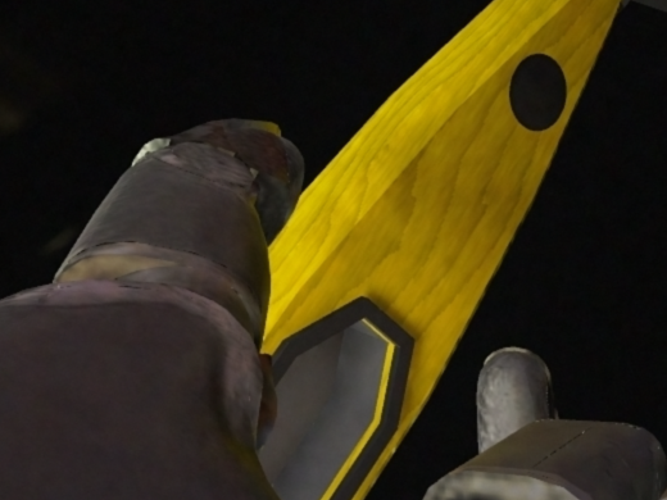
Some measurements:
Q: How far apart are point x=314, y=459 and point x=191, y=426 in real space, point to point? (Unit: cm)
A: 10.7 centimetres
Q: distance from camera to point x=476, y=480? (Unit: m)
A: 0.070 metres
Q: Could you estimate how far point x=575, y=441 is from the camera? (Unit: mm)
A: 84 millimetres
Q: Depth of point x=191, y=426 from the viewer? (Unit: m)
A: 0.061 metres
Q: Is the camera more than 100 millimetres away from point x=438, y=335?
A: yes
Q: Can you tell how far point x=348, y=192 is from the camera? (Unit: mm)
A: 152 millimetres
